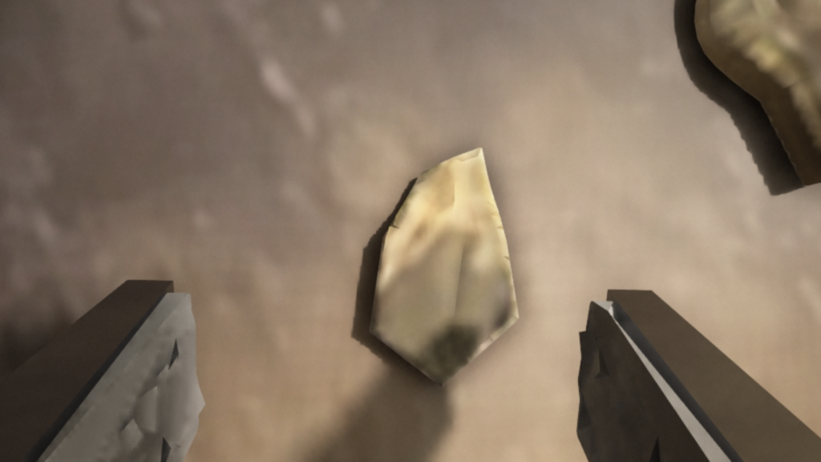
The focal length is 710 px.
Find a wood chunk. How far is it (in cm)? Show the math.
Location: (457, 292)
Endpoints: (412, 188), (460, 370)
Size in pixels = √((460 − 412)² + (370 − 188)²) = 188 px
True size ≈ 2.9 cm
Distance from the camera = focal length × true size / size in pixels = 710 × 2.9 / 188 = 11.0 cm
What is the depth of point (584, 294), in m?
0.115
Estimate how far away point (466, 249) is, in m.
0.106
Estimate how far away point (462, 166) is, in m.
0.105
